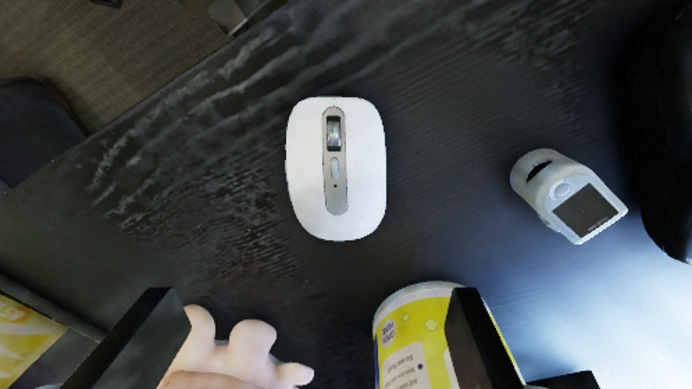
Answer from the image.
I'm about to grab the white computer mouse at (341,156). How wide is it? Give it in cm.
5.9

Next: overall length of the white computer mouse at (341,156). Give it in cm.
8.9

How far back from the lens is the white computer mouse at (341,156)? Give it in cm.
14.6

